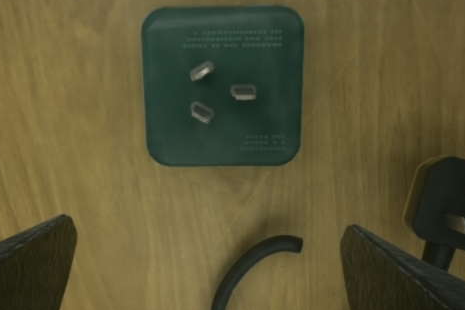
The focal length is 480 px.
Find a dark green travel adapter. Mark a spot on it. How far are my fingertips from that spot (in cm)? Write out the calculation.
Where the fingertips would meet: at (205, 209), depth ≈ 14.1 cm
Dark green travel adapter: at (238, 95), depth ≈ 14.9 cm
Forward = object depth − fingertip depth = 14.9 − 14.1 = 0.8 cm
Right of the fingertips ≈ 1.0 cm
Down from the fingertips ≈ -3.5 cm
Straight-line distance = √(forward² + right² + down²) = √(0.8² + 1.0² + (-3.5)²) = 3.7 cm
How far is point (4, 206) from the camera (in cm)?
24.2
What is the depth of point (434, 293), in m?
0.089
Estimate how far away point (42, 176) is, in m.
0.237
